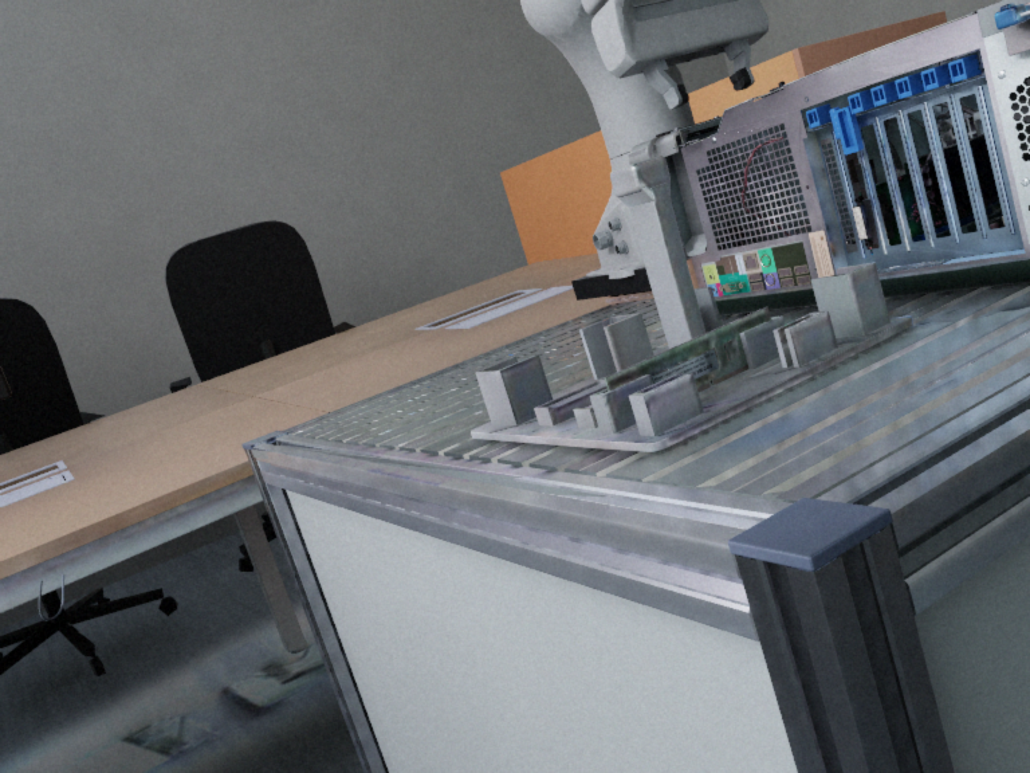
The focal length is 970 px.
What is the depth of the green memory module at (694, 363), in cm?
59.0
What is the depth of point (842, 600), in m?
0.322
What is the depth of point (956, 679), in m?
0.374
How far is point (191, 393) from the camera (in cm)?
230.0
